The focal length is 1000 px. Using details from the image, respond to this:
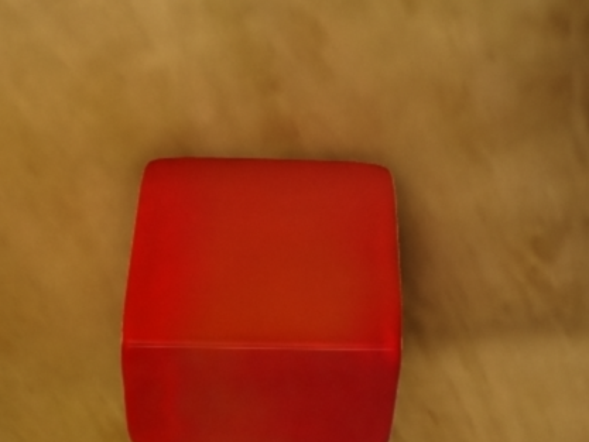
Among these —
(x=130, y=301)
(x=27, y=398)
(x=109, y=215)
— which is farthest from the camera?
(x=27, y=398)

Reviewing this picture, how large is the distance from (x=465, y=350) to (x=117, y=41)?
8.5 cm

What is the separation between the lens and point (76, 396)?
188mm

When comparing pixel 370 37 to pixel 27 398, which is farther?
pixel 27 398

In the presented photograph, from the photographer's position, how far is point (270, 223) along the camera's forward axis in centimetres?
15.1

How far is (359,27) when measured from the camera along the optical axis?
148 millimetres

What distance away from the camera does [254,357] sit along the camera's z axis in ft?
0.45

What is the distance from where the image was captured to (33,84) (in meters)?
0.15

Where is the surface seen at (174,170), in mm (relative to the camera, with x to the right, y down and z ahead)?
(-19, -8, 157)

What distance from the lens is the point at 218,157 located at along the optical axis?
0.16 m

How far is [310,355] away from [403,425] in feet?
0.21

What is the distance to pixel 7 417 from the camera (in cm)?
19.1

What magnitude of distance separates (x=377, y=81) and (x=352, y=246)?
0.084 ft

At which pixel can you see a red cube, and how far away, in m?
(239, 297), 0.142 m

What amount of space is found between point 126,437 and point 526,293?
0.268ft

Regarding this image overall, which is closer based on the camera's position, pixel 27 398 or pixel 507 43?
pixel 507 43

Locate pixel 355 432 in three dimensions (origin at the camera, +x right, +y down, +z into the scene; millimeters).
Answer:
(9, 31, 148)

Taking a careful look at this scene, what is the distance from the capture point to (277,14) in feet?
0.48
